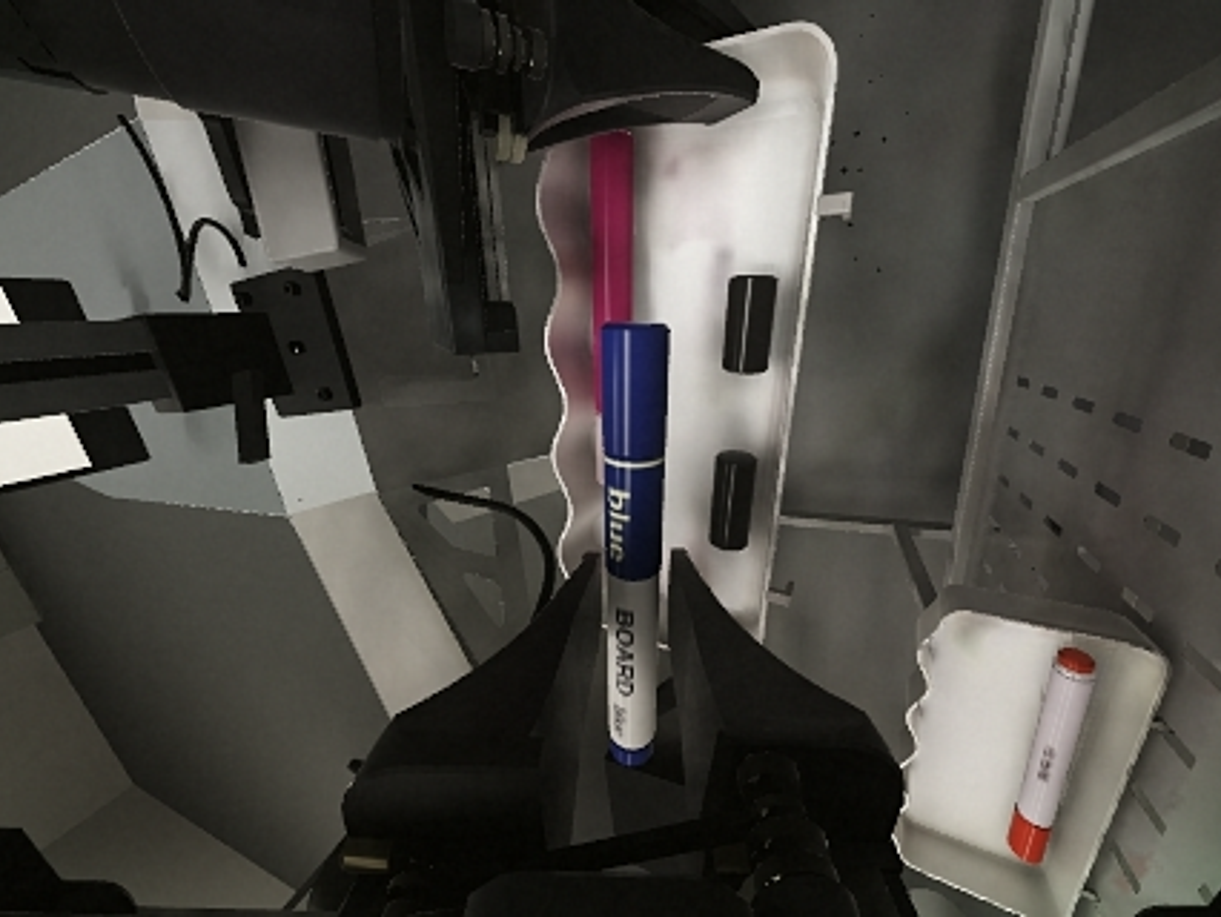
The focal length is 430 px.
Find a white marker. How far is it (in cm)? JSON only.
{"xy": [1053, 737], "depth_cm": 22.1}
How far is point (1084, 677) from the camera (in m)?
0.206
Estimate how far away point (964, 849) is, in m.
0.276
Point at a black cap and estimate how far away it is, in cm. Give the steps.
Pixel: (735, 497)
Edge pixels: (728, 552), (736, 450)
Size in pixels = √((736 − 728)² + (552 − 450)²) = 102 px
Real size ≈ 4.0 cm
Depth = focal length × real size / size in pixels = 430 × 4.0 / 102 = 16.9 cm
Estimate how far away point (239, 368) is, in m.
0.250
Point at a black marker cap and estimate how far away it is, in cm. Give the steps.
Pixel: (746, 302)
Edge pixels: (744, 375), (754, 275)
Size in pixels = √((754 − 744)² + (375 − 275)²) = 100 px
Real size ≈ 3.0 cm
Depth = focal length × real size / size in pixels = 430 × 3.0 / 100 = 12.9 cm
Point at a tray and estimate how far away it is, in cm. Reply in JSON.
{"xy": [990, 714], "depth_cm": 24.7}
